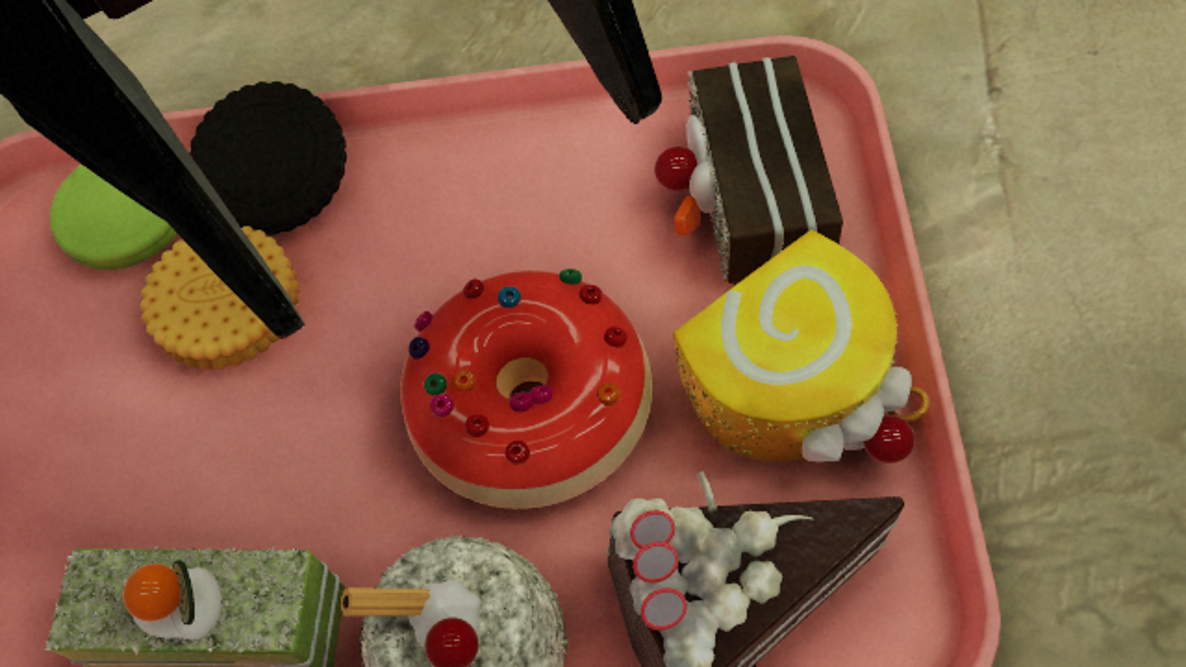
Query: the yellow dessert at pixel x=779, y=354 broader than 7 centimetres
Reply YES or NO.
Result: NO
Query: Determine whether the round red pastry at pixel x=449, y=347 is narrower than 16 centimetres. Reply YES or NO.
Result: YES
Query: Depth-wise, which is further back, the dark striped chocolate cake at pixel x=734, y=149 or the brown chocolate cake slice at pixel x=788, y=566?
Result: the dark striped chocolate cake
